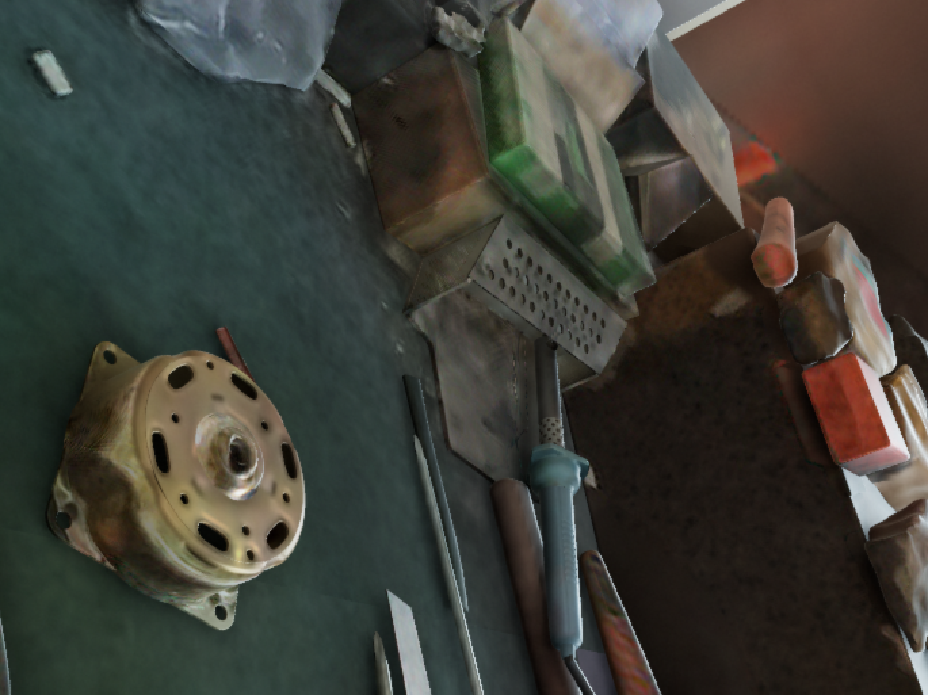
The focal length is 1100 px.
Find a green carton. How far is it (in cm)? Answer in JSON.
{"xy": [523, 94], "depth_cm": 60.0}
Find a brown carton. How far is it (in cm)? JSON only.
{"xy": [439, 98], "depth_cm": 59.6}
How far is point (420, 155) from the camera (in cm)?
59.4
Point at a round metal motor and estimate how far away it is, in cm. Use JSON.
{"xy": [140, 518], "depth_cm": 33.1}
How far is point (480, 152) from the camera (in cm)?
57.5
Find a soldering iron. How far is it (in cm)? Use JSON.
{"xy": [558, 474], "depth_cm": 58.6}
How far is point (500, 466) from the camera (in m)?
0.594
